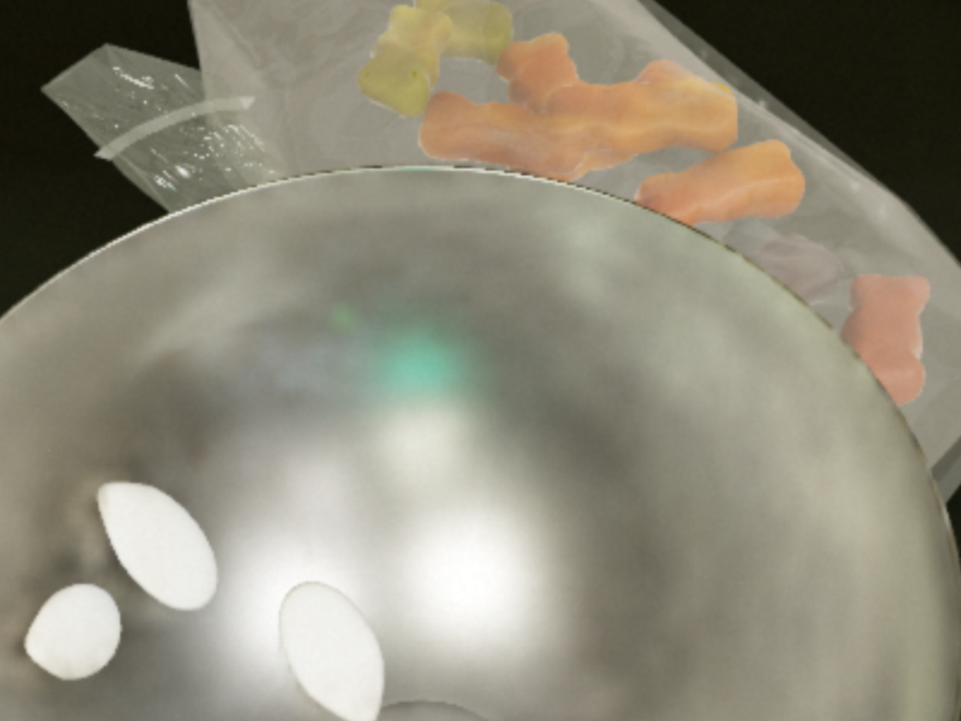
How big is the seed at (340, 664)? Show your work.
True size: about 2.1 cm
Edge pixels: (294, 586), (374, 720)
Size in the image = sqrt((374 - 294)^2 + (720 - 586)^2) = 156 px
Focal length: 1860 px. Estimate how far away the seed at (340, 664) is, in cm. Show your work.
Distance from the camera = focal length * true size / size in the image = 1860 * 2.1 / 156 = 25.0 cm
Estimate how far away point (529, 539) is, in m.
0.260
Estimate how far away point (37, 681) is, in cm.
23.4
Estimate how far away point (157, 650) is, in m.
0.248
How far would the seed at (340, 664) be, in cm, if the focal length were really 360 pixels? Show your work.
Distance from the camera = focal length * true size / size in the image = 360 * 2.1 / 156 = 4.8 cm
